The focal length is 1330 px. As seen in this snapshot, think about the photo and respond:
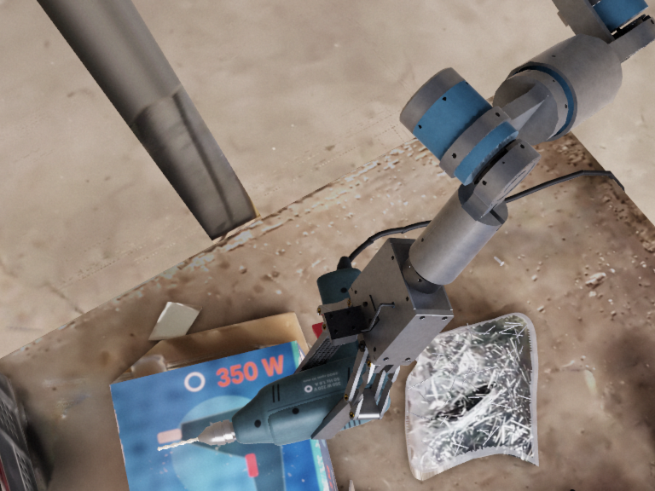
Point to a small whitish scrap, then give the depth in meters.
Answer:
(178, 314), 1.501 meters

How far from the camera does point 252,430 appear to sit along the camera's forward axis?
1.27 meters

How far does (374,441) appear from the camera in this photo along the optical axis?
4.582 feet

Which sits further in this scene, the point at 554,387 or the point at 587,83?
the point at 554,387

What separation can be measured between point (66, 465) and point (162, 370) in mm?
146

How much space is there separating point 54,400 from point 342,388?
0.37 m

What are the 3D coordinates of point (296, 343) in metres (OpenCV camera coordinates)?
(-0.033, 0.103, 1.401)

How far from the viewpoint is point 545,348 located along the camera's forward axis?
1433mm

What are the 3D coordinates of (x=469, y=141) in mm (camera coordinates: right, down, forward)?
(109, -80, 1029)

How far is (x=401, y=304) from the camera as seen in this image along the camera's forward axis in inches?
44.90

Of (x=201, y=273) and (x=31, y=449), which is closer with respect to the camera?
(x=31, y=449)

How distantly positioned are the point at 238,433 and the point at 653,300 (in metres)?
0.49

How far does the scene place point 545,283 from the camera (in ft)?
4.84

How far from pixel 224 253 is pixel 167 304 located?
91 mm

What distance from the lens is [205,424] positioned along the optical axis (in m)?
1.36

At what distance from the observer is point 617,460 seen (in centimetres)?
135.7

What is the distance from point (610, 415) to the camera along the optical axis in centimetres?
138.4

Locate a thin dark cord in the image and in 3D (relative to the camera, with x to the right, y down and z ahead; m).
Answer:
(536, 189), at (0.231, -0.062, 1.476)

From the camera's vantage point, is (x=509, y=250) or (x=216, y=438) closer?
(x=216, y=438)
